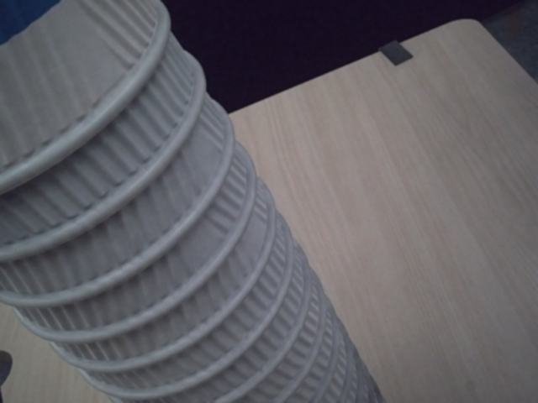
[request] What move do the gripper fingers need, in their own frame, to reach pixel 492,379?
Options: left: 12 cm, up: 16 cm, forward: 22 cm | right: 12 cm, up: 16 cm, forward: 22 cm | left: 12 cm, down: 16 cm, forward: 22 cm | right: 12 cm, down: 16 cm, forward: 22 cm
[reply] right: 12 cm, down: 16 cm, forward: 22 cm
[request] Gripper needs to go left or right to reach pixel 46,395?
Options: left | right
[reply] left
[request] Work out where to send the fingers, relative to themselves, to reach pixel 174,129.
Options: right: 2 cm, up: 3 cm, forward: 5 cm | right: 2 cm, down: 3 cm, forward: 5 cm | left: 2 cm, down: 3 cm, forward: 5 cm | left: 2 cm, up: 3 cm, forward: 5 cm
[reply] left: 2 cm, up: 3 cm, forward: 5 cm
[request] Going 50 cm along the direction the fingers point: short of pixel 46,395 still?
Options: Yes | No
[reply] No
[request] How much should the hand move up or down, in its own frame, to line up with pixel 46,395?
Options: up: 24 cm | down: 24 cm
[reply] down: 24 cm
